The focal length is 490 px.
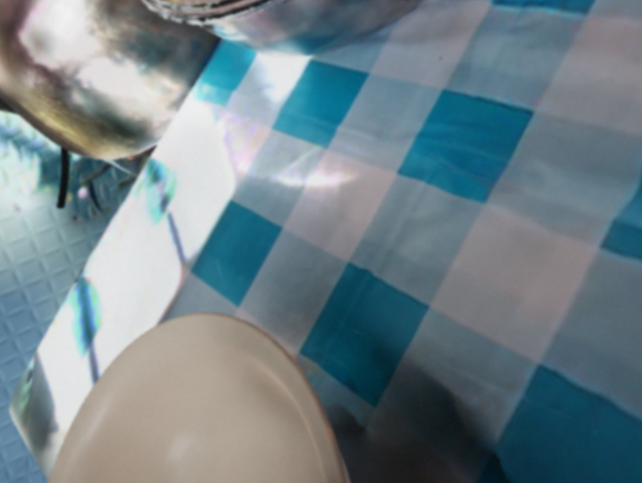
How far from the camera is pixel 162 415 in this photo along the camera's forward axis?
16.2cm

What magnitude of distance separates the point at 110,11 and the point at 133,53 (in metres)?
0.03

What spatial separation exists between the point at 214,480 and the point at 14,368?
0.70m

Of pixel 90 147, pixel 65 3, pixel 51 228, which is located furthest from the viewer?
pixel 51 228

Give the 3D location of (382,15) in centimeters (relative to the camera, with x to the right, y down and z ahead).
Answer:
(3.5, -12.8, 28.2)

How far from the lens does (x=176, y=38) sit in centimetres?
38.9

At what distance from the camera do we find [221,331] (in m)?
0.13

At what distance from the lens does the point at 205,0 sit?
27.2cm

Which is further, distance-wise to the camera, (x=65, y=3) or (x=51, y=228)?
(x=51, y=228)

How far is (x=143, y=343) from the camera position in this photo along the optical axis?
151 mm

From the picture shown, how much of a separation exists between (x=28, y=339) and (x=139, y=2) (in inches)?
21.81

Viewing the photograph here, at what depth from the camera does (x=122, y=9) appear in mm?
366

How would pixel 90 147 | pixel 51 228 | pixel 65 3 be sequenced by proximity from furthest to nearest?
pixel 51 228, pixel 90 147, pixel 65 3

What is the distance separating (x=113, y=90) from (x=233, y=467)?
326 mm

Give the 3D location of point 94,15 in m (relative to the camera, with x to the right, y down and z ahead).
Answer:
(-0.159, -0.159, 0.362)

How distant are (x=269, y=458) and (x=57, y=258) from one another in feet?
2.18

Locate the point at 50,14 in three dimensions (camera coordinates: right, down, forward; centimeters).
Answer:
(-18.7, -15.7, 35.8)

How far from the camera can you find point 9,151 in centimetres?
63.0

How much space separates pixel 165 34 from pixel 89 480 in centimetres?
32.8

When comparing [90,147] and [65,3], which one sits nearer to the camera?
[65,3]

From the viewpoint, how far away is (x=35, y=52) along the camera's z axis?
1.214ft

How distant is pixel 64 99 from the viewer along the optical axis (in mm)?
395
